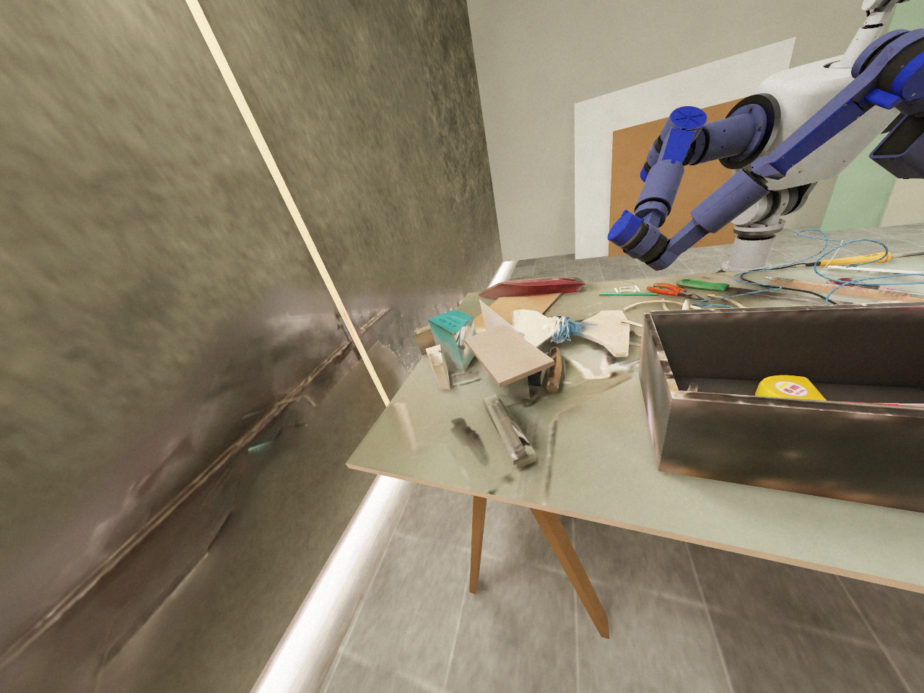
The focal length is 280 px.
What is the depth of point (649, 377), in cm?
48.4
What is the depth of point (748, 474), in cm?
37.5
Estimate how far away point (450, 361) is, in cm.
76.1
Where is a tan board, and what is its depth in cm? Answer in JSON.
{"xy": [504, 346], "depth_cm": 61.5}
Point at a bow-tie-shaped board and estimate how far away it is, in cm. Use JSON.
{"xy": [545, 329], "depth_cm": 71.5}
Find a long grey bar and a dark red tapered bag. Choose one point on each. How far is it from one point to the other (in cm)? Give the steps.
Long grey bar: at (497, 411), depth ≈ 52.7 cm
Dark red tapered bag: at (556, 286), depth ≈ 97.5 cm
Difference across the image ≈ 41.9 cm
Depth difference = 97.5 - 52.7 = 44.8 cm
Straight-line distance = √(difference across the image² + depth difference²) = √(41.9² + 44.8²) = 61.3 cm
